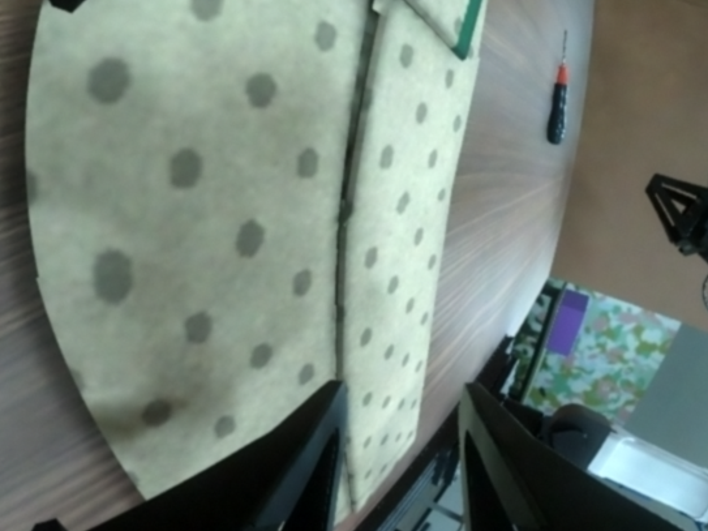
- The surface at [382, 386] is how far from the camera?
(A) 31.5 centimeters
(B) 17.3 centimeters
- B
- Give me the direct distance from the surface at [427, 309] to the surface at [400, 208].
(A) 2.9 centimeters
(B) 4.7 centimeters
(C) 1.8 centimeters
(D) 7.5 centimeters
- D
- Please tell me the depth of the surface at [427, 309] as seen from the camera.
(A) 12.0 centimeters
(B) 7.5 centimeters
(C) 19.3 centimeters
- C
